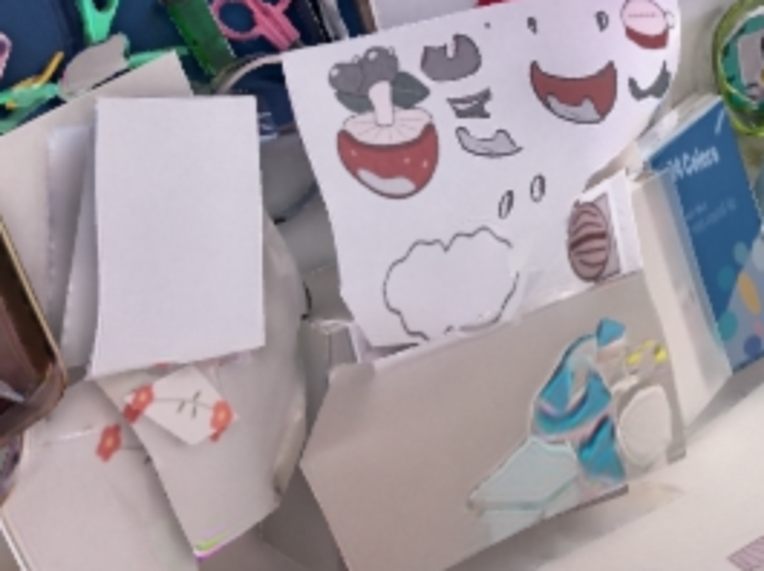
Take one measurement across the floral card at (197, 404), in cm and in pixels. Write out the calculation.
Real size ≈ 11.4 cm
Endpoints: (139, 438), (302, 343)
Size in the image = √((302 − 139)² + (438 − 343)²) = 189 px
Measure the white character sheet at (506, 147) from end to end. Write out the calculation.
Real size ≈ 17.4 cm
Endpoints: (474, 8), (537, 282)
Size in the image = √((537 − 474)² + (282 − 8)²) = 281 px
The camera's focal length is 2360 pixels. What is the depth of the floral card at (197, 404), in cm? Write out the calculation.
Distance from the camera = focal length × real size / size in the image = 2360 × 11.4 / 189 = 142.3 cm
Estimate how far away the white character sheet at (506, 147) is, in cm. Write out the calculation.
Distance from the camera = focal length × real size / size in the image = 2360 × 17.4 / 281 = 146.1 cm
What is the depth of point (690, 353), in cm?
160.7
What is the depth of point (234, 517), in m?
1.370
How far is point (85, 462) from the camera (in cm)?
132.5
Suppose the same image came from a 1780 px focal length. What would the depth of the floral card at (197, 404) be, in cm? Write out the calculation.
Distance from the camera = focal length × real size / size in the image = 1780 × 11.4 / 189 = 107.4 cm
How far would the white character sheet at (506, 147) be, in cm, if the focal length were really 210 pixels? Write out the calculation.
Distance from the camera = focal length × real size / size in the image = 210 × 17.4 / 281 = 13.0 cm
